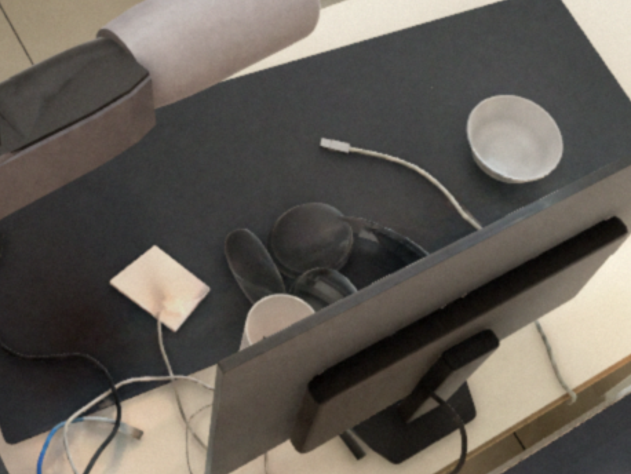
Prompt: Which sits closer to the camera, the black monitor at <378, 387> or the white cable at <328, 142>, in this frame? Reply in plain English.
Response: the black monitor

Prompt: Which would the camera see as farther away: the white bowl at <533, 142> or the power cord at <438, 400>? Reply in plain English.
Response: It would be the white bowl.

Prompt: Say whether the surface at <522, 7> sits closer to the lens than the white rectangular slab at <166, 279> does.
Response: no

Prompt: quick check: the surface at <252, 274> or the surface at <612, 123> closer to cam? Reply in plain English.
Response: Should be the surface at <252, 274>.

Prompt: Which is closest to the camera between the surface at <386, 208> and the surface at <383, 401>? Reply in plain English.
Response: The surface at <383, 401> is in front.

